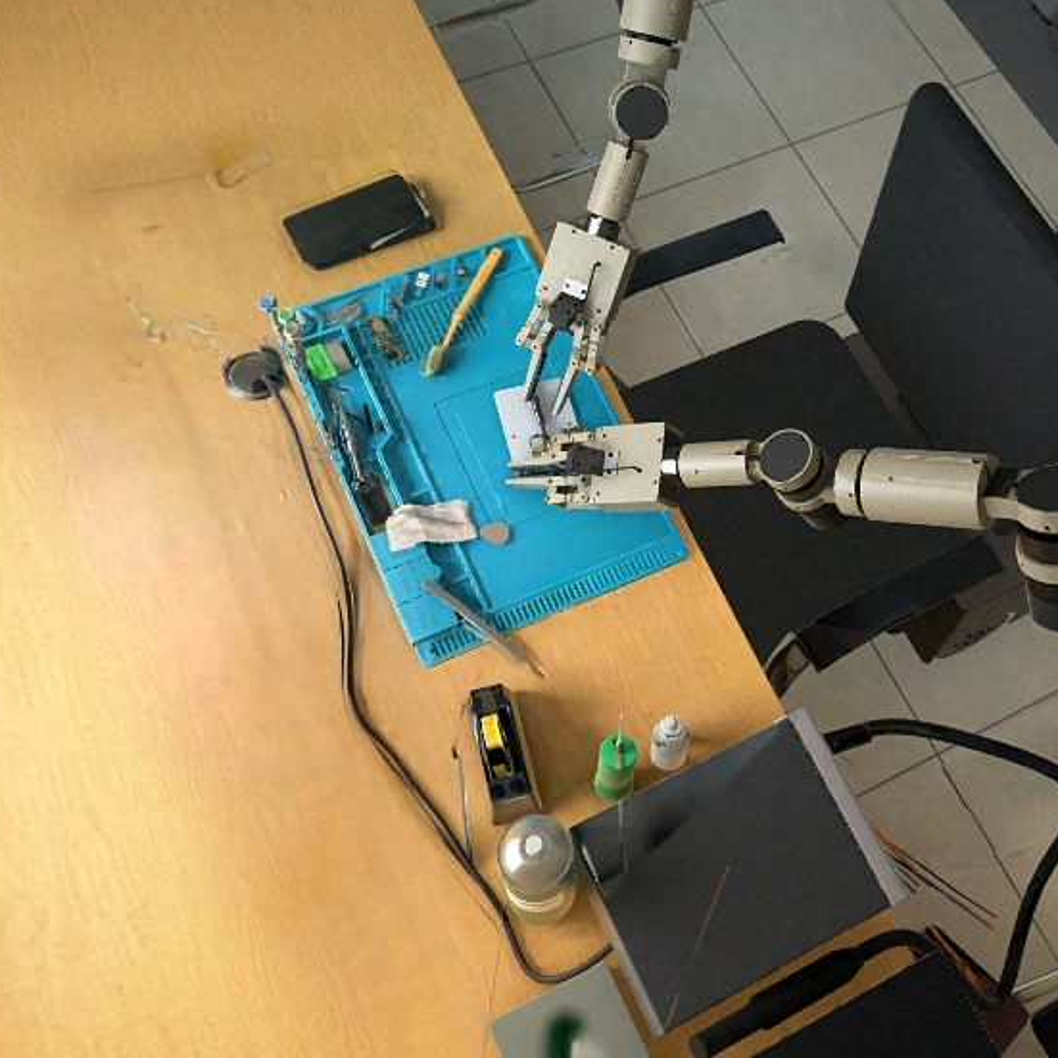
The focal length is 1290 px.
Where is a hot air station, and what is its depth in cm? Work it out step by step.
Pixel: (732, 838)
Edges: (605, 936), (860, 806)
Size in the image = sqrt((860 - 605)^2 + (936 - 806)^2) = 286 px
Physical size ≈ 24.9 cm
Distance from the camera = focal length * physical size / size in the image = 1290 * 24.9 / 286 = 112.3 cm
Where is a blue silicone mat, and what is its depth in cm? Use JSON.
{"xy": [509, 588], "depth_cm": 134.6}
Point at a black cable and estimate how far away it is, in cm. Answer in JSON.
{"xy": [358, 715], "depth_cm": 126.6}
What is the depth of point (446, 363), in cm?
145.6
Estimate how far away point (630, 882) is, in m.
1.10
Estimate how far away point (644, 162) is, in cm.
129.8
